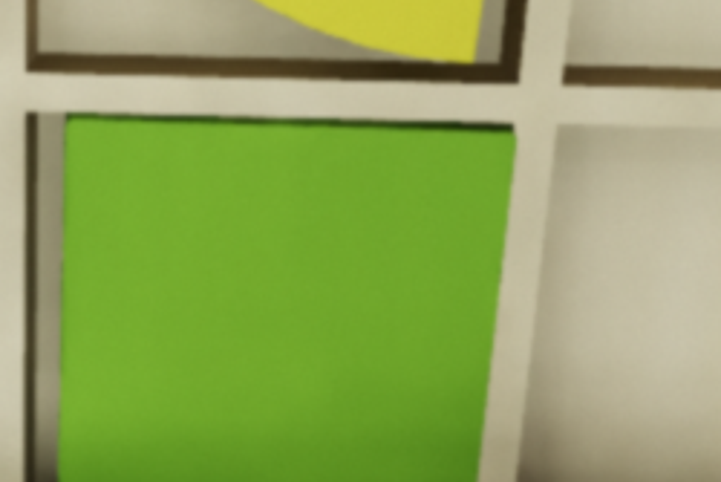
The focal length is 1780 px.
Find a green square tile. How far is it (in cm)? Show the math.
Location: (312, 264)
Endpoints: (61, 309), (495, 319)
Size in the image = √((495 − 61)² + (319 − 309)²) = 434 px
Real size ≈ 2.5 cm
Depth = focal length × real size / size in the image = 1780 × 2.5 / 434 = 10.3 cm
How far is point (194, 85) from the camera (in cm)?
9.6
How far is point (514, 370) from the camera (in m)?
0.102
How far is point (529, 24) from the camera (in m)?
0.095
